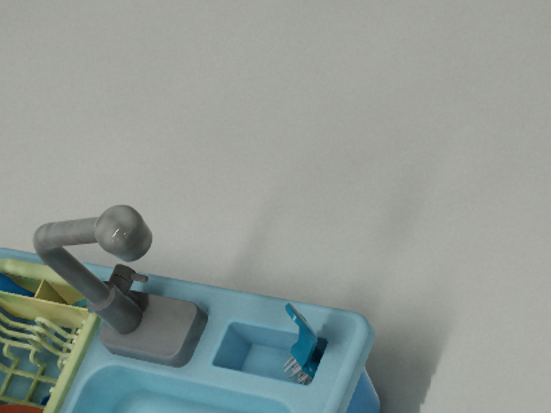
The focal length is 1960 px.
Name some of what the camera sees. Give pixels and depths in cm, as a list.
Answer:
- yellow green dish rack (48, 299): 157.9 cm
- blue utensil (303, 361): 140.7 cm

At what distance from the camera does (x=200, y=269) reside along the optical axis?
1637 mm

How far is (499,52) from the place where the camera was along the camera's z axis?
1599mm

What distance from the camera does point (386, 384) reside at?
1.487 m

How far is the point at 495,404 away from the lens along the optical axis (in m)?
1.432

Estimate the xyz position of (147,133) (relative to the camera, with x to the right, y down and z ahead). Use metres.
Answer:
(-0.114, -0.065, 1.750)

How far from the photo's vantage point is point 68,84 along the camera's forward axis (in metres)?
1.834

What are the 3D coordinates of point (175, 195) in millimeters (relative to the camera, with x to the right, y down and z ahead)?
(-87, -10, 1695)

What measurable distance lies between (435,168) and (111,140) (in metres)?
0.340

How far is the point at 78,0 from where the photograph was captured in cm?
188.8

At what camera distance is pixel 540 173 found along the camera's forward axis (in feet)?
4.979

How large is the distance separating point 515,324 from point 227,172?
1.088ft

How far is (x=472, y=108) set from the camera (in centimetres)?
158.3

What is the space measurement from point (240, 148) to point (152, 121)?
109mm
